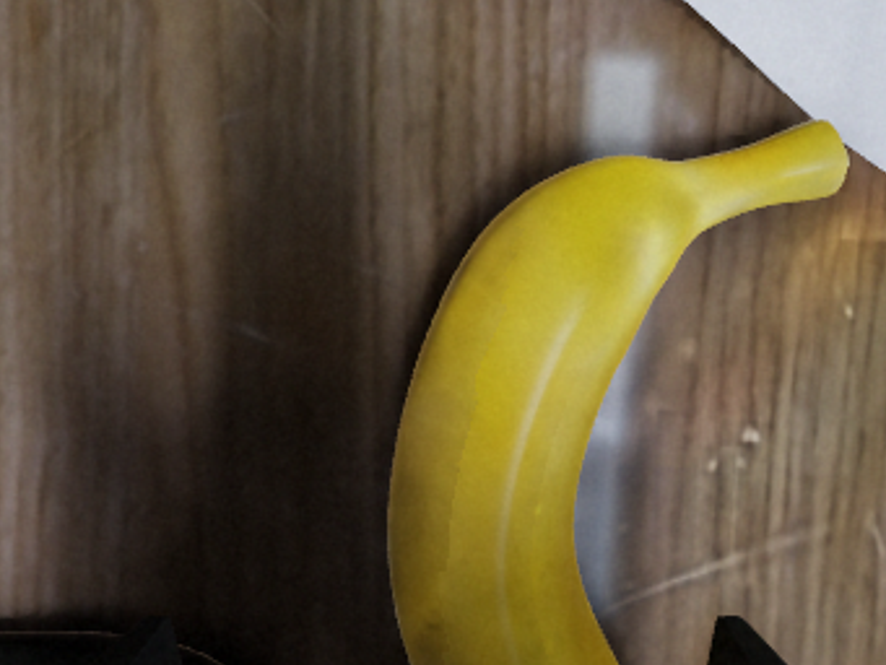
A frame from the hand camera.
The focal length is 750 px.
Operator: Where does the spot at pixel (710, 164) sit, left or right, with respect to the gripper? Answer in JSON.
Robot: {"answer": "right"}
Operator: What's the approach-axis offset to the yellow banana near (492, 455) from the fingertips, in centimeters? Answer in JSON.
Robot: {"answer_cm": 3.0}
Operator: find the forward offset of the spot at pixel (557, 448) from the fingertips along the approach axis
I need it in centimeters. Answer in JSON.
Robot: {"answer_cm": 3.3}
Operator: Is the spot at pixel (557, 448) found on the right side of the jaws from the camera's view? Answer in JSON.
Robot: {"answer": true}
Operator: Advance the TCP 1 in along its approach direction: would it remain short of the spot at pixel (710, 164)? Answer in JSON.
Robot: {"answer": true}
